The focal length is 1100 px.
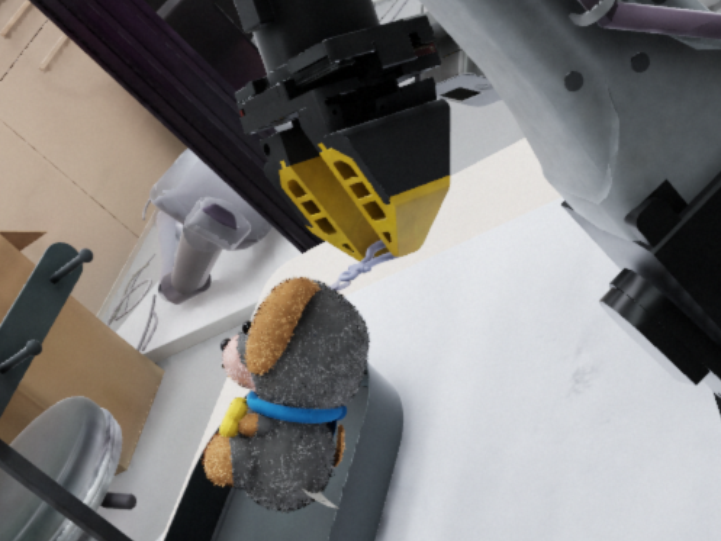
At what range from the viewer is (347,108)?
1.584 ft

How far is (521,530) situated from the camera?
512mm

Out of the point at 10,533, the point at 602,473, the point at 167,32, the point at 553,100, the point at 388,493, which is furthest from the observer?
the point at 167,32

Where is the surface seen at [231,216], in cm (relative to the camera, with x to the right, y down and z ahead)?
(-28.0, -11.6, 238.7)

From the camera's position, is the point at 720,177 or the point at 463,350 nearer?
the point at 720,177

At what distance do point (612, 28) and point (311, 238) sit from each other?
1.408m

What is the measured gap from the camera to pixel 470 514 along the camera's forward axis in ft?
1.783

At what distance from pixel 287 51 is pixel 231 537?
12.81 inches

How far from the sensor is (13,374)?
1.947 ft

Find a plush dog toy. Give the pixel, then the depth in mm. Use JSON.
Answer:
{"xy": [309, 357], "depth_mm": 473}

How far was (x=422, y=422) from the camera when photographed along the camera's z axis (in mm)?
623

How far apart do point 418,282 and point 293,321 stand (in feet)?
0.887

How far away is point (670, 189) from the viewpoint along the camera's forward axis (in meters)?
0.305

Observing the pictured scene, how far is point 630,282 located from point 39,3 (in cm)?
132.8

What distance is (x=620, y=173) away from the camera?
30.1cm

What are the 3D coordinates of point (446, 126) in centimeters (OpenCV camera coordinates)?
(3.8, -6.4, 49.5)

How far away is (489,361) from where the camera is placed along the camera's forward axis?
2.024ft

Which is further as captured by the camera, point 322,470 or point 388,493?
point 388,493
